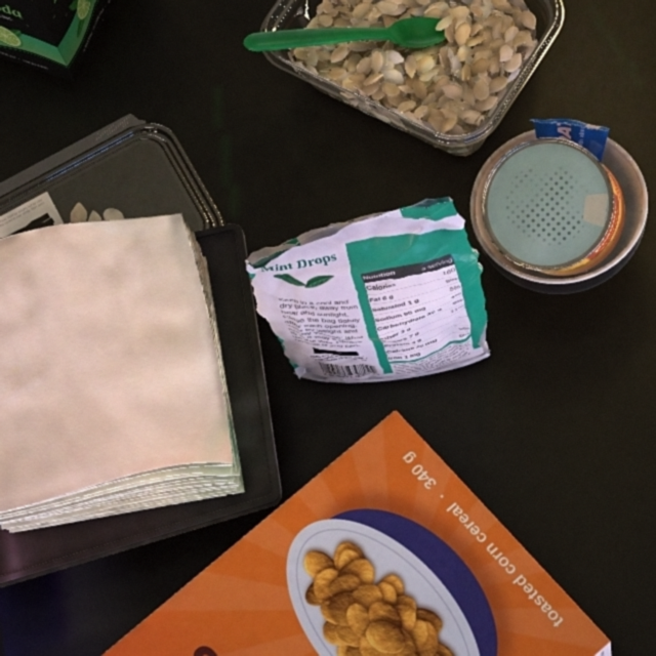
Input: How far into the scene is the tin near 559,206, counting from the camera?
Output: 1.21 meters.
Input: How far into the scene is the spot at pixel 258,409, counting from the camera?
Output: 1.24 meters.
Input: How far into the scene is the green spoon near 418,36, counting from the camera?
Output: 1.35 meters.
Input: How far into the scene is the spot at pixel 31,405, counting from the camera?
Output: 1.22 meters.
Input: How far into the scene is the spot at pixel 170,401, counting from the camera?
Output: 1.20 meters.
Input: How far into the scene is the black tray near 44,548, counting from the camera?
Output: 1.23 meters.
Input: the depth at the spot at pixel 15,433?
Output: 1.21 meters.
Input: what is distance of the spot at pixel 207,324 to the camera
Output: 1.22 meters.
